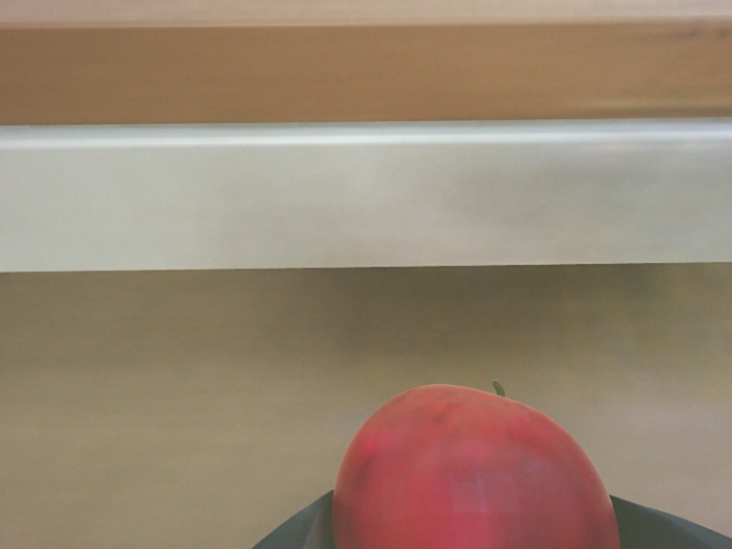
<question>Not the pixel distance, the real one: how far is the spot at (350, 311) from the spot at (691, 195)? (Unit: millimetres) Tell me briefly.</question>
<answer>Roughly 194 mm.</answer>
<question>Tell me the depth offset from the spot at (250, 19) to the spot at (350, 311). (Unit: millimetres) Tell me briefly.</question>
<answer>The gap is 184 mm.</answer>
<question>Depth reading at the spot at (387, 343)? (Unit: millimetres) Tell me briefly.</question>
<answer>It's about 283 mm away.</answer>
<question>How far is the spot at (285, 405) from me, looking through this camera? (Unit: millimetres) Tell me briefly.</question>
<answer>The camera is 259 mm from the spot at (285, 405).</answer>
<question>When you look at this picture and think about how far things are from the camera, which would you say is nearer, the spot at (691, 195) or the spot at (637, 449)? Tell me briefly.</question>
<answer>The spot at (691, 195), it seems.</answer>
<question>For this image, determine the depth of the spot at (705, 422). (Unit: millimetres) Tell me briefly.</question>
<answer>The depth is 253 mm.</answer>
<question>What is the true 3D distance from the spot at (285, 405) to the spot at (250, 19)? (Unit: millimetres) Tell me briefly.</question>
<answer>Roughly 202 mm.</answer>
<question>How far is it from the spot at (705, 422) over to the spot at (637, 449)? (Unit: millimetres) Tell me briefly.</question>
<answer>Just about 46 mm.</answer>
